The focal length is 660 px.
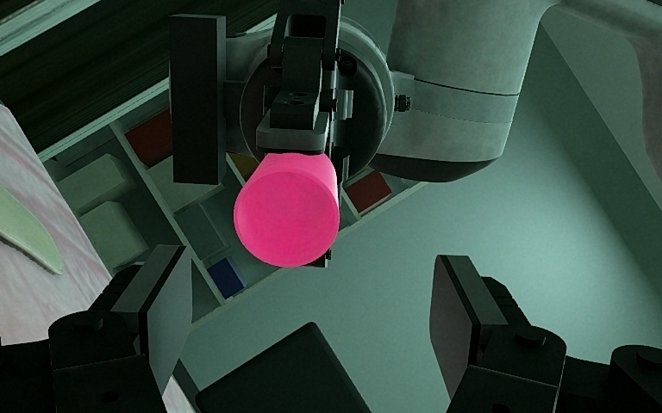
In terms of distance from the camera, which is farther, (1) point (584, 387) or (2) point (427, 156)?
(2) point (427, 156)

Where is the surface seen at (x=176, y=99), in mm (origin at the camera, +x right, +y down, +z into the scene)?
(-83, -58, 356)

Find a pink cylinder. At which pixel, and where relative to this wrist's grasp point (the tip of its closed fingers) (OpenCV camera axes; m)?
[271, 220], offset (-0.015, -0.015, 0.069)

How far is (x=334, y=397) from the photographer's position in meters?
1.71

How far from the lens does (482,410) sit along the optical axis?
8.2 centimetres

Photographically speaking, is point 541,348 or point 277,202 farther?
point 277,202

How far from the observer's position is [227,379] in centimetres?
169.9

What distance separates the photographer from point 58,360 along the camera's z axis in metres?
0.10

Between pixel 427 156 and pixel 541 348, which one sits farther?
pixel 427 156

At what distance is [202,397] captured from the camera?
5.550 feet

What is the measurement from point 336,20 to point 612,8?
0.862 ft

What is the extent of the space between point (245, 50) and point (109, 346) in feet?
0.96

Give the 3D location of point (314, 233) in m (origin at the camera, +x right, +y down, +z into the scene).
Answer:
(-0.005, 0.009, 0.214)

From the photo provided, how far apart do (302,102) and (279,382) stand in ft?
5.13

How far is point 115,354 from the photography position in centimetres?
10.1

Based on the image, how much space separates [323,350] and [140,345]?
64.33 inches

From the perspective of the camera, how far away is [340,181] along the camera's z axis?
0.28 metres

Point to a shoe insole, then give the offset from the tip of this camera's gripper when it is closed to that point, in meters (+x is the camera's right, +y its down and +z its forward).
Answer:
[32,239], offset (-0.315, 0.015, 0.556)

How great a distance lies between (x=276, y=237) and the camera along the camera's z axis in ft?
0.70
